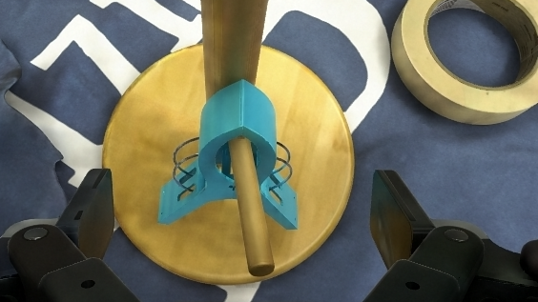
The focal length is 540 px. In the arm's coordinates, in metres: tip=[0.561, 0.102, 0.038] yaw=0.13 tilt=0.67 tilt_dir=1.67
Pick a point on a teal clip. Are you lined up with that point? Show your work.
Teal clip: pixel (223, 113)
Where the gripper would land if lowered vertically: (240, 197)
Offset right in the picture ≈ -0.006 m
Offset up in the picture ≈ 0.035 m
Picture right, in the arm's axes = (cos(yaw), sin(yaw)) = (cos(0.13), sin(0.13)) = (0.992, 0.130)
Picture up, in the arm's axes = (-sin(yaw), cos(yaw)) = (-0.130, 0.992)
Move = offset right · picture right + offset up · picture up = -0.006 · (0.992, 0.130) + 0.035 · (-0.130, 0.992) = (-0.011, 0.034) m
Goal = tip + move = (0.561, 0.102) + (-0.011, 0.034) = (0.550, 0.136) m
Length of the move = √((-0.011)² + 0.034²) = 0.036 m
Lined up (within 0.02 m)? 0.036 ≥ 0.02, so no
